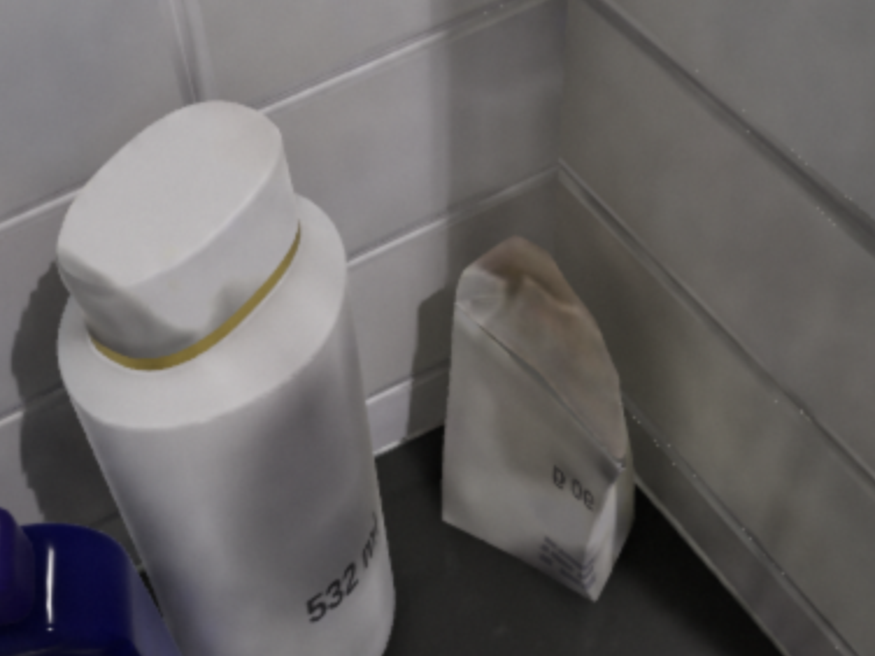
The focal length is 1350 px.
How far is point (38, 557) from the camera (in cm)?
31.9
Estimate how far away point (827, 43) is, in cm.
29.5
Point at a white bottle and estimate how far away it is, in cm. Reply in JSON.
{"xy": [264, 417], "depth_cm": 31.9}
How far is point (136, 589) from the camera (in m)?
0.340
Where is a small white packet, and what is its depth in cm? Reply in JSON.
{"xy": [571, 501], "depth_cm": 43.2}
